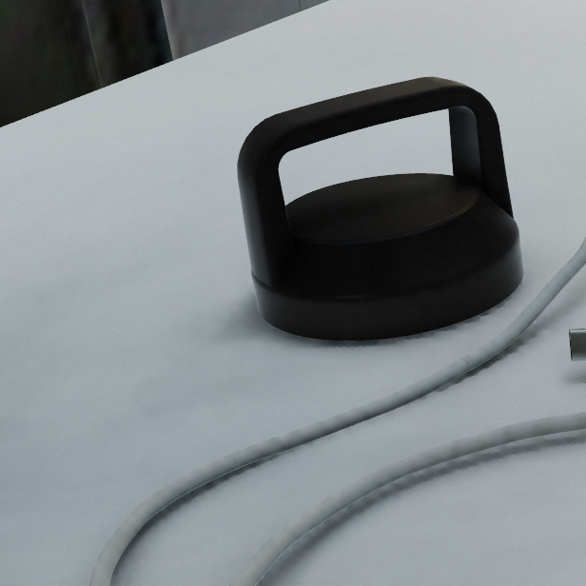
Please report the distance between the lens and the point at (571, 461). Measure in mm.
288

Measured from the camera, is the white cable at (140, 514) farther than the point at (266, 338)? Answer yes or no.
no

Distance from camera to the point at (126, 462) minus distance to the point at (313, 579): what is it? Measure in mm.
58

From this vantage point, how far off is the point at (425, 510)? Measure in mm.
280

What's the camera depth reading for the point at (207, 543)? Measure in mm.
281

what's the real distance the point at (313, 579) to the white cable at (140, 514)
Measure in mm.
44

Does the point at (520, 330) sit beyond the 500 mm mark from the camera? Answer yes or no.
no

